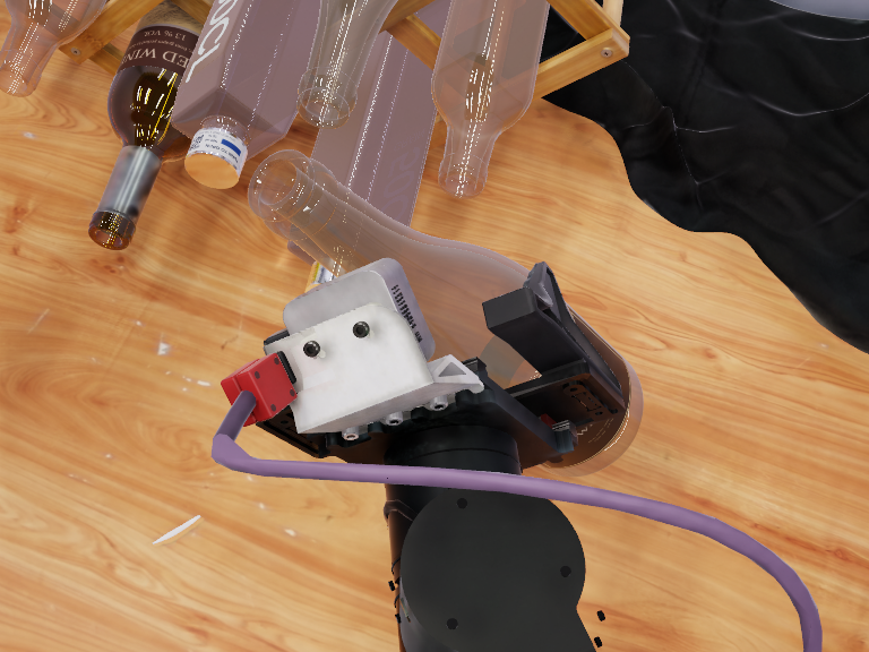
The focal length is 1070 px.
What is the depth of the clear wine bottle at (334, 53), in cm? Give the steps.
Real size ≈ 3.1 cm
Endpoints: (312, 45), (365, 66)
Apparent size = √((365 − 312)² + (66 − 45)²) = 57 px
Distance = focal length × real size / apparent size = 1070 × 3.1 / 57 = 58.2 cm
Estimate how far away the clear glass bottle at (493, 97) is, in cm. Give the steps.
Real size ≈ 6.5 cm
Endpoints: (431, 86), (529, 104)
Apparent size = √((529 − 431)² + (104 − 86)²) = 100 px
Distance = focal length × real size / apparent size = 1070 × 6.5 / 100 = 69.5 cm
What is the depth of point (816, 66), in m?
0.880
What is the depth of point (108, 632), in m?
0.656
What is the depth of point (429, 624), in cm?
31.9
